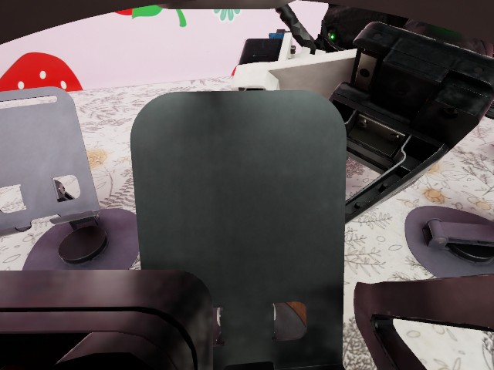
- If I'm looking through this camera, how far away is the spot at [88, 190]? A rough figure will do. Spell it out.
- Sixteen centimetres.
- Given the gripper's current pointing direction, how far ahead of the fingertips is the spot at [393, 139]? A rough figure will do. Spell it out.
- Four centimetres.
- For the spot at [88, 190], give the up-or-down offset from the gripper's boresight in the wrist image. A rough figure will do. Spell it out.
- Up five centimetres.
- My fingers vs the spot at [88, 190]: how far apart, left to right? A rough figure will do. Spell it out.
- Left nine centimetres.
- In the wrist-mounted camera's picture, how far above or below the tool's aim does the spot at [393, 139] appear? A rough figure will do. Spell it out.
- Up seven centimetres.
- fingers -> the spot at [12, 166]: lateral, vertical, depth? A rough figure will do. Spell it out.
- Left thirteen centimetres / up six centimetres / forward five centimetres.
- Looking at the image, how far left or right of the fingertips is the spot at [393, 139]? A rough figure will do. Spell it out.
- Right eight centimetres.
